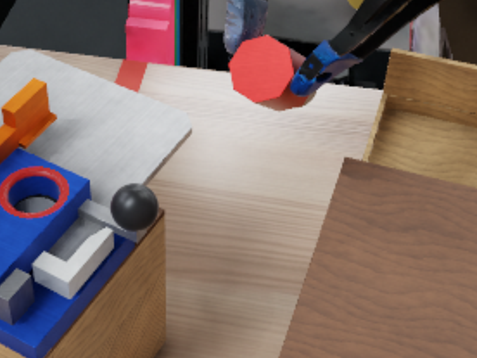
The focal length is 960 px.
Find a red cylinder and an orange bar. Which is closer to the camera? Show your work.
Red cylinder: at (267, 68), depth ≈ 41.7 cm
Orange bar: at (26, 123), depth ≈ 46.7 cm
Compare the depths: 41.7 < 46.7
Closer to the camera: red cylinder
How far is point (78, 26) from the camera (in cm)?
115.4
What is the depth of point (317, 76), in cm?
41.9
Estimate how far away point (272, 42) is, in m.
0.417
